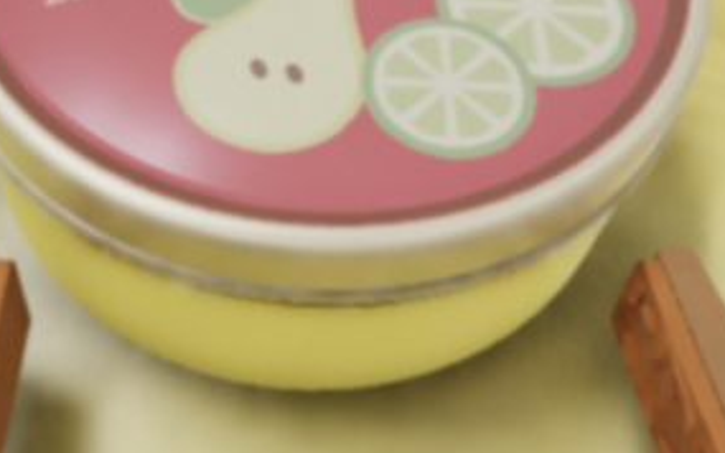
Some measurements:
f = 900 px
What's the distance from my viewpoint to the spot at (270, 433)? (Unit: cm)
11.8cm.
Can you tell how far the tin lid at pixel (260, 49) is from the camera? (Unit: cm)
10.0cm.
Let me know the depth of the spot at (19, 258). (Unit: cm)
12.6cm.
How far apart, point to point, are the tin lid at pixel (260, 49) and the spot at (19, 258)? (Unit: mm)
52mm.
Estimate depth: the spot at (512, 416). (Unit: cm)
12.3cm.
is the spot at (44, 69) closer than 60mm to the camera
No.
